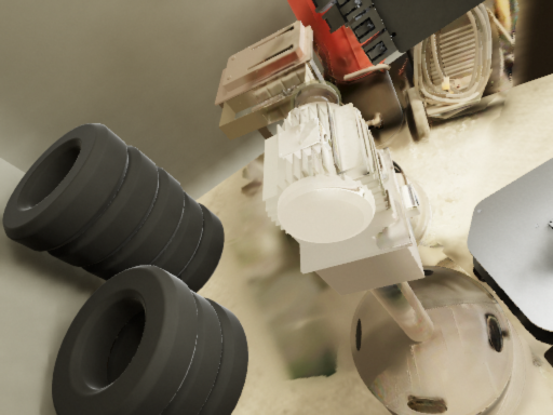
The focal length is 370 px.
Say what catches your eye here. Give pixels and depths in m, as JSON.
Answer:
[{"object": "finned motor", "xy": [317, 165], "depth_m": 0.556}]

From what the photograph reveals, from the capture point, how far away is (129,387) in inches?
56.24

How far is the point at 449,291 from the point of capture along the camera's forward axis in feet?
4.320

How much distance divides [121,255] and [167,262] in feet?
0.864

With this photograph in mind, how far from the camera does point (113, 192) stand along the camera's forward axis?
1.862m

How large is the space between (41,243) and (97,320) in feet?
1.511

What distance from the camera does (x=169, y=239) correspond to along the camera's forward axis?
209.8 centimetres

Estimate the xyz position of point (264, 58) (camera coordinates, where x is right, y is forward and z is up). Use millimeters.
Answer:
(-42, 1265, 506)

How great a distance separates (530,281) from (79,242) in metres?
1.904

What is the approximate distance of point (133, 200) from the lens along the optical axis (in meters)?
1.915

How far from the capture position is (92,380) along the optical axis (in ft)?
5.507

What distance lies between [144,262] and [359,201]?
1760 mm

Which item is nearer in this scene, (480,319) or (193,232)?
(480,319)

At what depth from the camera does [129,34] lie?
6.820 ft

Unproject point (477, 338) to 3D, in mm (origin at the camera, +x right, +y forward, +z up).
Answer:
(650, 1198, -423)

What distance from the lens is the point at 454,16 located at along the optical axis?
397 millimetres

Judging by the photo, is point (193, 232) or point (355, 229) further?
point (193, 232)

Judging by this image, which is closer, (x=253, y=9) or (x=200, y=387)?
(x=200, y=387)
